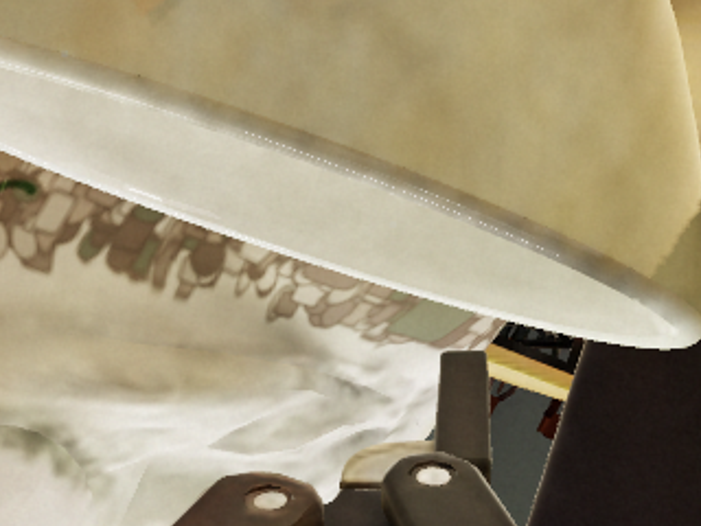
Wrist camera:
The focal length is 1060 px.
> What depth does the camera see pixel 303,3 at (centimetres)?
roughly 9.7 centimetres
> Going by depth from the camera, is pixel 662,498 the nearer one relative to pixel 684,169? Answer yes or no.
no
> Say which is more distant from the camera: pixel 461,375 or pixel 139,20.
pixel 461,375
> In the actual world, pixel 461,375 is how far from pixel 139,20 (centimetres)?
roughly 7.8 centimetres
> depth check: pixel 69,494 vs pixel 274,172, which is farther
pixel 69,494
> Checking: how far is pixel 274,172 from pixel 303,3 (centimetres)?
roughly 12.0 centimetres
